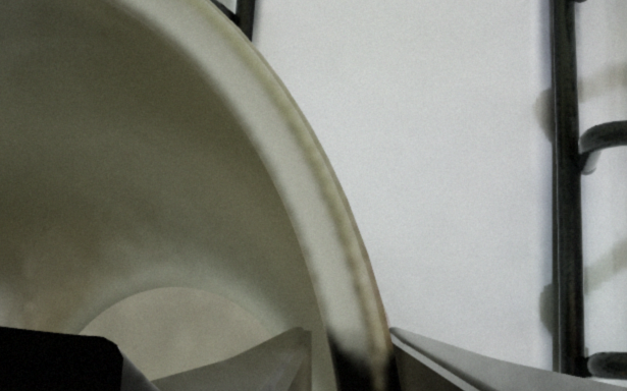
1. I want to know how far the burner grate near [569, 194] is from the camera. Measure in cm. Just the number.
22.4
2. Depth estimate for the spot at [133, 117], please. Measure in cm. Just the number.
17.4
3. How much distance separates the camera from the spot at [573, 286] (cm)? Just the number.
21.7
4. Is the spot at [587, 371] or the spot at [581, 111] the nearer one?
spot at [587, 371]
5. Work out how far the spot at [274, 89] is from the camera's viewpoint. Measure in cm. Just the number.
9.3
